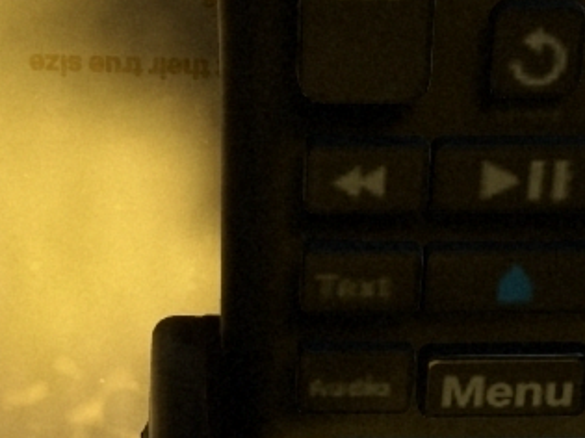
Input: How far is the spot at pixel (218, 290) from me, looking through this camera? Tell me briefly.
Output: The spot at pixel (218, 290) has a depth from the camera of 198 mm.
Input: what depth is the spot at pixel (12, 115) at
Tell me briefly.
Output: The z-distance from the camera to the spot at pixel (12, 115) is 187 mm.
Input: distance camera the spot at pixel (563, 279)
Tell me briefly.
Output: Looking through the camera, the spot at pixel (563, 279) is about 142 mm away.
Input: Based on this photo, what's the distance between the spot at pixel (563, 279) and the spot at pixel (91, 414)? Tell me briefly.
Output: The distance from the spot at pixel (563, 279) to the spot at pixel (91, 414) is 81 mm.
Input: From where this photo was taken, how far away is the spot at pixel (91, 414)? Tell me briefly.
Output: The depth of the spot at pixel (91, 414) is 205 mm.
Input: Estimate depth: the spot at pixel (246, 110). Tell me briefly.
Output: From where the picture was taken, the spot at pixel (246, 110) is about 137 mm away.
Input: What distance is the spot at pixel (4, 216) from the camera at? Tell me briefly.
Output: The range from the camera to the spot at pixel (4, 216) is 192 mm.
